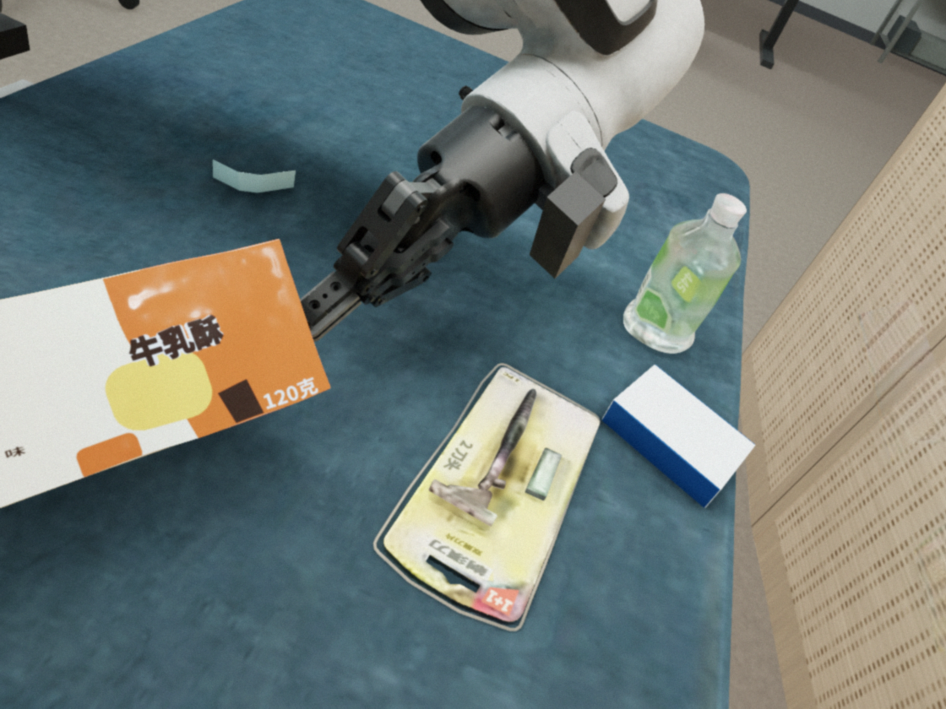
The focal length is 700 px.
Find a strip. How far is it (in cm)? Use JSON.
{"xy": [227, 175], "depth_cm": 61.5}
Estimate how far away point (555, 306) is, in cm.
64.0
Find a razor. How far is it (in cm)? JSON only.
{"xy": [530, 434], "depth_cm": 51.5}
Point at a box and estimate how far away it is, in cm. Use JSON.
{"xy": [116, 362], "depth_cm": 32.7}
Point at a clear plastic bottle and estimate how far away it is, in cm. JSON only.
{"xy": [682, 296], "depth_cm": 59.3}
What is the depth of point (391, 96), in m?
0.834
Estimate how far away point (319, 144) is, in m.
0.712
